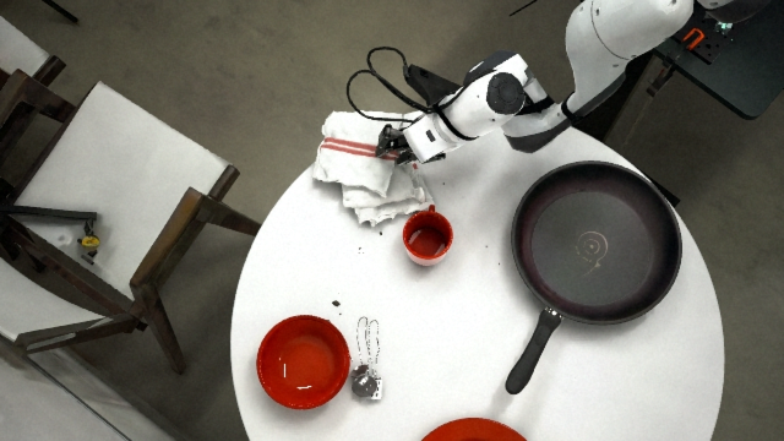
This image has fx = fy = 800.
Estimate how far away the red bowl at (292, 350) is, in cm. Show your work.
Actual size ≈ 16.5 cm
Edges: (269, 395), (336, 328)
Size in the image = √((336 - 269)² + (395 - 328)²) = 95 px
Depth = focal length · actual size / size in the image = 800 · 16.5 / 95 = 138.9 cm
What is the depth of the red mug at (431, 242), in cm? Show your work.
Actual size ≈ 10.0 cm
Edges: (410, 217), (444, 257)
Size in the image = √((444 - 410)² + (257 - 217)²) = 52 px
Depth = focal length · actual size / size in the image = 800 · 10.0 / 52 = 153.8 cm
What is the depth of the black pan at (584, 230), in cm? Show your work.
Actual size ≈ 27.8 cm
Edges: (520, 276), (674, 282)
Size in the image = √((674 - 520)² + (282 - 276)²) = 154 px
Depth = focal length · actual size / size in the image = 800 · 27.8 / 154 = 144.4 cm
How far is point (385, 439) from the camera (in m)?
1.426
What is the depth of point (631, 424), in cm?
142.6
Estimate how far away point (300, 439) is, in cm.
142.8
